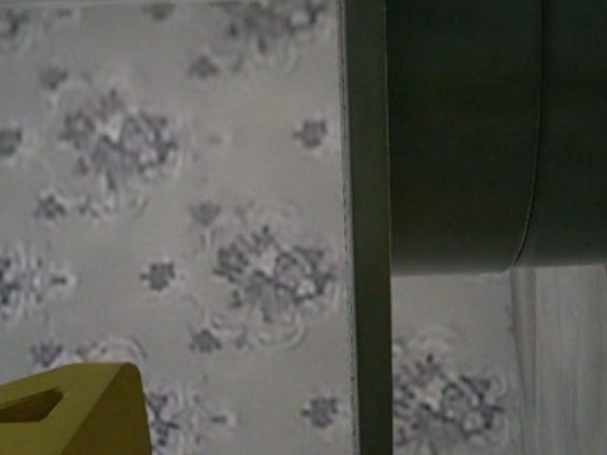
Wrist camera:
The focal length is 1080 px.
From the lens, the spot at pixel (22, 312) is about 447 millimetres away.
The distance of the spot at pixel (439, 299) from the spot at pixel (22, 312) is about 170 millimetres.
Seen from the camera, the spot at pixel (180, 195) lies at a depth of 453 millimetres.
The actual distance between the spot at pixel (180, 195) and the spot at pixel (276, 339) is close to 72 millimetres.
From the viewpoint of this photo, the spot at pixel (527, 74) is 138 millimetres away.
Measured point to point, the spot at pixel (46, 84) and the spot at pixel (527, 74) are 358 millimetres apart.
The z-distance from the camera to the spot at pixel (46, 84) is 465 millimetres.
